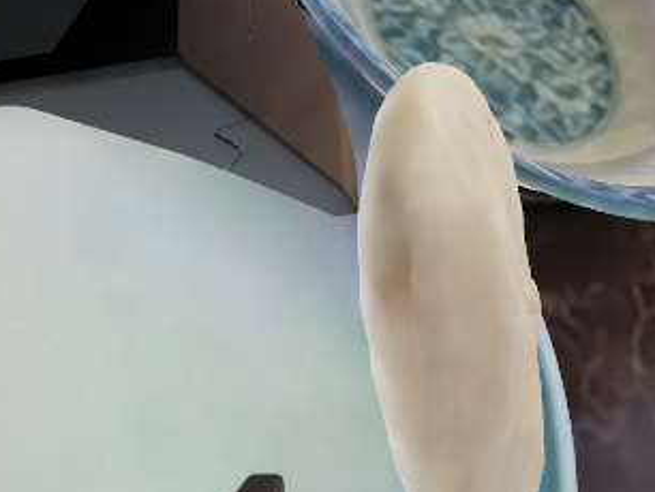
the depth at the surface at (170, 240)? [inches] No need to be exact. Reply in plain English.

The distance between the lens and the surface at (170, 240) is 11 in.

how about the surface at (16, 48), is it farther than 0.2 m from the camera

no

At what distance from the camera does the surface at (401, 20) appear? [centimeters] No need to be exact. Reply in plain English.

The camera is separated from the surface at (401, 20) by 34 cm.

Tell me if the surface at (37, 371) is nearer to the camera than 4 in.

no

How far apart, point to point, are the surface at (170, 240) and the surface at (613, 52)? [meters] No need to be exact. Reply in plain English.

The distance of the surface at (170, 240) from the surface at (613, 52) is about 0.16 m.

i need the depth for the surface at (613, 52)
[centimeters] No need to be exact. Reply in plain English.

The surface at (613, 52) has a depth from the camera of 37 cm.

